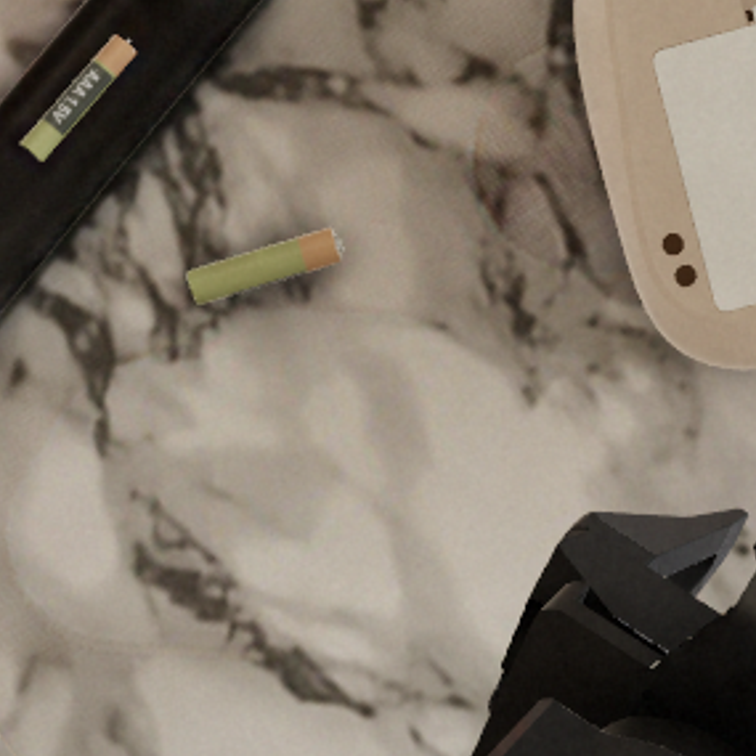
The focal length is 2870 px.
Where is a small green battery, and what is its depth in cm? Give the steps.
Position in the image: (202, 282)
Endpoints: (191, 288), (341, 242)
Apparent span = √((341 - 191)² + (288 - 242)²) = 157 px
Real span ≈ 4.4 cm
Depth = focal length × real span / apparent span = 2870 × 4.4 / 157 = 80.4 cm
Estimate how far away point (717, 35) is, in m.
0.753
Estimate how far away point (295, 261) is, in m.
0.802
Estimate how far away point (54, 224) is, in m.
0.811
